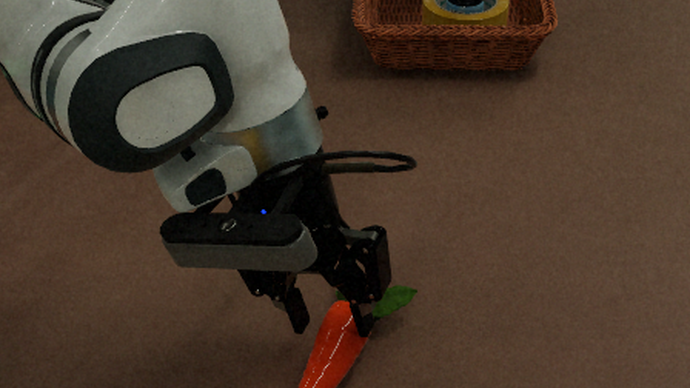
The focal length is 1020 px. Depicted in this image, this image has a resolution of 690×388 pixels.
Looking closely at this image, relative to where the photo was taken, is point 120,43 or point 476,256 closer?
point 120,43

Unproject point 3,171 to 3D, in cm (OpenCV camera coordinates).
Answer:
(-37.8, -2.5, 112.0)

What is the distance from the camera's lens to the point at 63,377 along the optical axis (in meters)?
0.88

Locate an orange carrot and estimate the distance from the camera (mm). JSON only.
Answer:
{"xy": [338, 345], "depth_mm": 857}

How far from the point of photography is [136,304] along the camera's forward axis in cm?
95.2

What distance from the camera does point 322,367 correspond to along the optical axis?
843 mm

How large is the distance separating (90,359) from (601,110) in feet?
2.15

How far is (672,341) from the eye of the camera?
2.973 feet

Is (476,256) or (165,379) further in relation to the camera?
(476,256)

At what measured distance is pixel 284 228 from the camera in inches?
28.00

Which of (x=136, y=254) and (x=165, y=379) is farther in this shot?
(x=136, y=254)

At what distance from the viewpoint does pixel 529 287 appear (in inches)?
37.93

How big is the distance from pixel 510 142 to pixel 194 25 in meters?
0.56

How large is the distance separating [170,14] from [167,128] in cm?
7.5

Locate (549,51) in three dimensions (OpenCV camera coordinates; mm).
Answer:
(261, -182, 1310)

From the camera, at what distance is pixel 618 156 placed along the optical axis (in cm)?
112.8

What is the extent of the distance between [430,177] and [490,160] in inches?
2.93

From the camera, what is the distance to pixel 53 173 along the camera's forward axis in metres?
1.12
